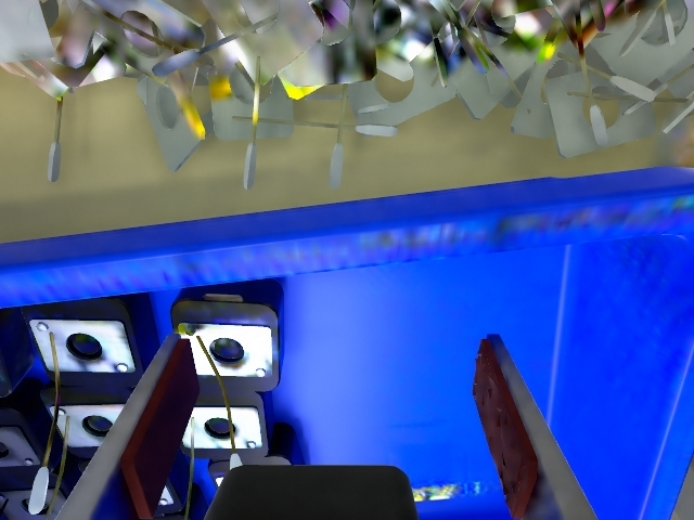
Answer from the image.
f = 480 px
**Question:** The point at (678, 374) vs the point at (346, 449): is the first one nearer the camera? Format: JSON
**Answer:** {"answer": true}

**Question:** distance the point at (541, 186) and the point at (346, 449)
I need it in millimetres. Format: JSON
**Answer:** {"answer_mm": 198}

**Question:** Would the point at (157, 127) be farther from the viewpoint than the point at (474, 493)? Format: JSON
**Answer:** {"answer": false}

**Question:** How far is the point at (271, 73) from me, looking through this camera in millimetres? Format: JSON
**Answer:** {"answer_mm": 155}

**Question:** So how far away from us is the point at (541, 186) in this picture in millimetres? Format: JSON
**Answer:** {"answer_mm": 149}

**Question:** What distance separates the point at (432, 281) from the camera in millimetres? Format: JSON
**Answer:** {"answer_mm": 221}

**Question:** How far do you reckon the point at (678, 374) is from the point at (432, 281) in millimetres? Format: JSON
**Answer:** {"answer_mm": 100}

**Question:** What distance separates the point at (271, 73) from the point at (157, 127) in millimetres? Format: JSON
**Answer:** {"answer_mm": 53}

